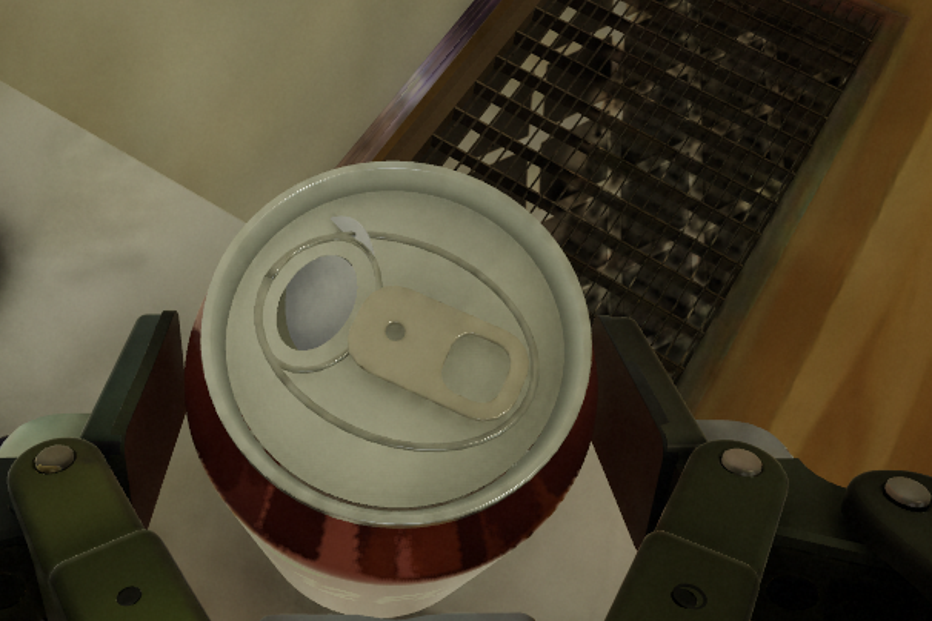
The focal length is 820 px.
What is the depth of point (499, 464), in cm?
10.9
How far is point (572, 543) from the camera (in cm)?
22.0
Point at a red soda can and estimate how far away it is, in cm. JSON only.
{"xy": [436, 455], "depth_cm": 10.9}
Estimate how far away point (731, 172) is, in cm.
108.1
